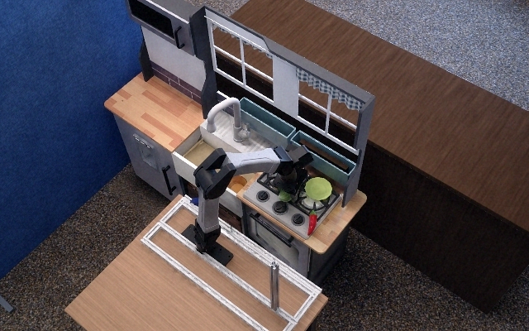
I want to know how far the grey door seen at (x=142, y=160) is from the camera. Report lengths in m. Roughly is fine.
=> 2.5m
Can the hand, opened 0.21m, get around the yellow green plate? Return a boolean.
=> true
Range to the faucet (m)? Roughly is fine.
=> 2.1m
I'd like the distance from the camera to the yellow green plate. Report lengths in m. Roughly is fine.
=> 2.1m
